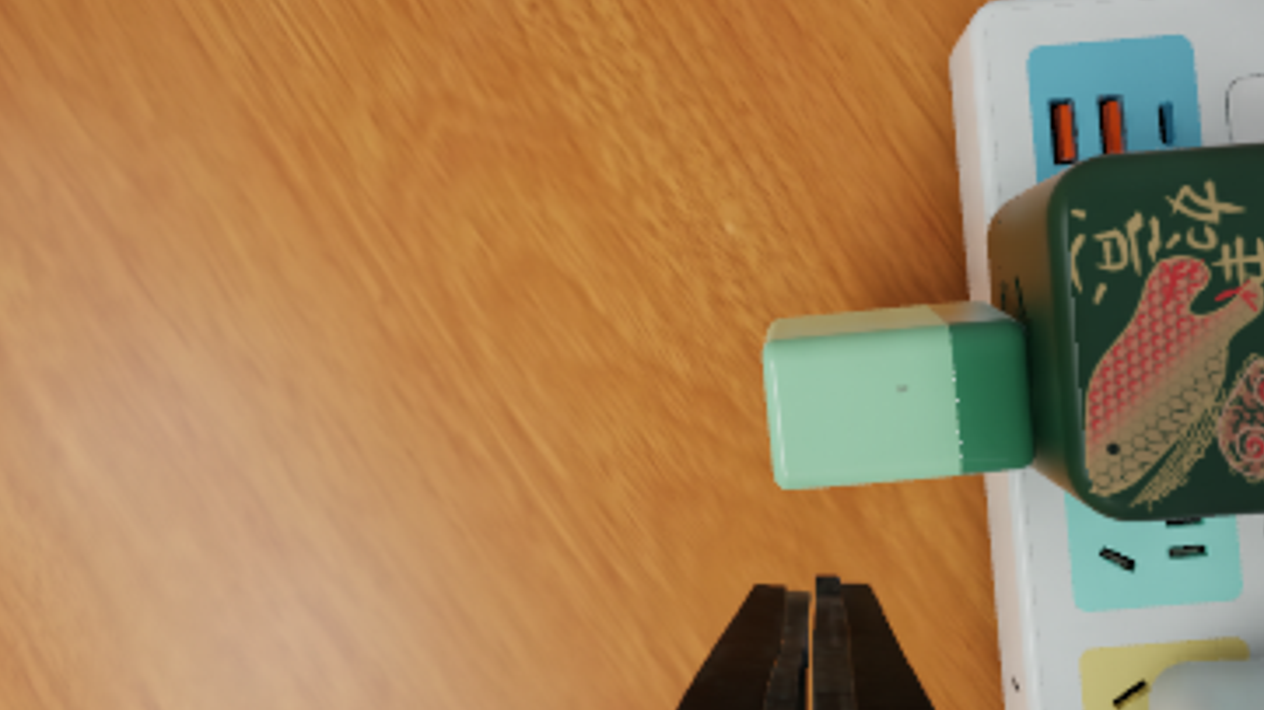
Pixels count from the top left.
Prompt: How far back from the lens is the light green plug at (824, 428)?
A) 0.116 meters
B) 0.171 meters
Response: B)

Prompt: is the light green plug at (824, 428) thinner than 0.1 meters across
A) No
B) Yes
Response: B)

